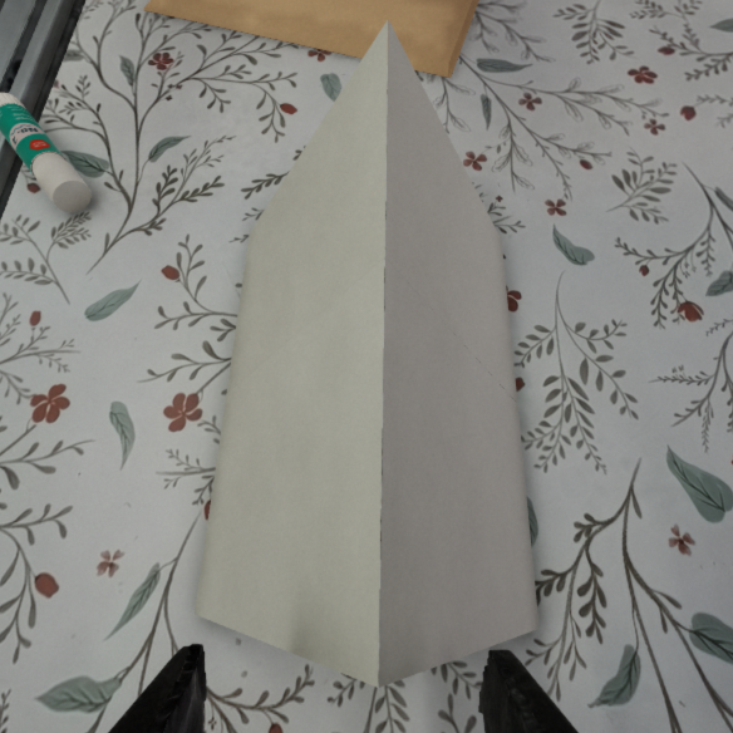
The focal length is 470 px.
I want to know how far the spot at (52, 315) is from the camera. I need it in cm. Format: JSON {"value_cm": 23.6}
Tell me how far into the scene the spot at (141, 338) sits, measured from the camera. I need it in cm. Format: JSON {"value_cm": 23.2}
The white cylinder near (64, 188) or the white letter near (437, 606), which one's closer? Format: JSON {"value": "white letter"}
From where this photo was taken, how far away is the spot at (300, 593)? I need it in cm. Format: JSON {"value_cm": 11.6}
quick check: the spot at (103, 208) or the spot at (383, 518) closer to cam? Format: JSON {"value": "spot at (383, 518)"}
